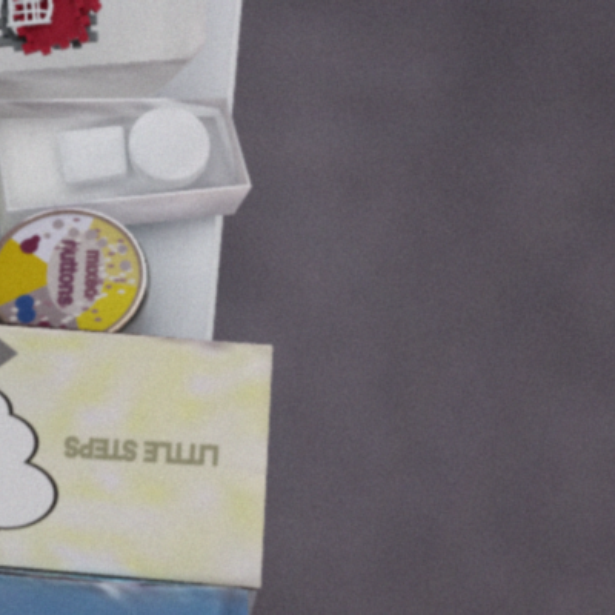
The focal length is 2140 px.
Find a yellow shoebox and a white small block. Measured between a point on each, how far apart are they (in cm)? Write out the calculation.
Yellow shoebox: pixel (192, 448), depth ~ 137.7 cm
White small block: pixel (102, 160), depth ~ 151.9 cm
Gap across the image ~ 20.7 cm
Depth gap = 151.9 - 137.7 = 14.2 cm
Distance = sqrt(gap across the image**2 + depth gap**2) = sqrt(20.7**2 + 14.2**2) = 25.1 cm
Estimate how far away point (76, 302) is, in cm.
145.7
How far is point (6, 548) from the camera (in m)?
1.345
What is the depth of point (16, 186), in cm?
151.8
